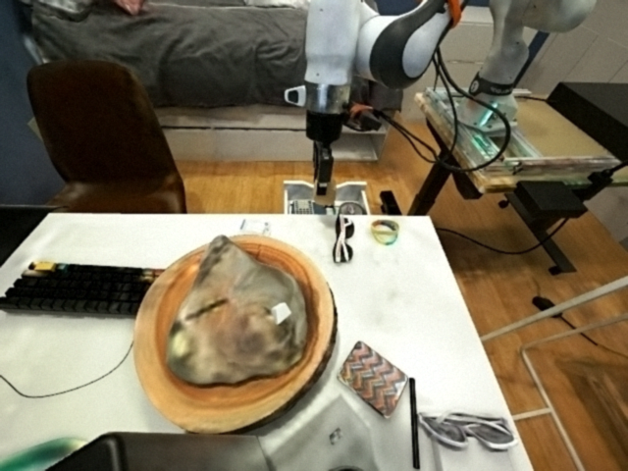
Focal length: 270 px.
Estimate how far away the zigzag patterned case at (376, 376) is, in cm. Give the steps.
True size: about 8.1 cm
Endpoints: (360, 398), (387, 361)
Apparent size = sqrt((387 - 360)^2 + (398 - 361)^2) = 46 px
Depth = focal length * true size / apparent size = 270 * 8.1 / 46 = 47.5 cm
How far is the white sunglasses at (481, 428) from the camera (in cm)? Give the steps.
True size: about 14.2 cm
Endpoints: (424, 426), (513, 430)
Apparent size = sqrt((513 - 424)^2 + (430 - 426)^2) = 89 px
Depth = focal length * true size / apparent size = 270 * 14.2 / 89 = 43.1 cm
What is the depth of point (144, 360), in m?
0.41
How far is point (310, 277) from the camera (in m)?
0.52
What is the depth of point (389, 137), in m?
2.32
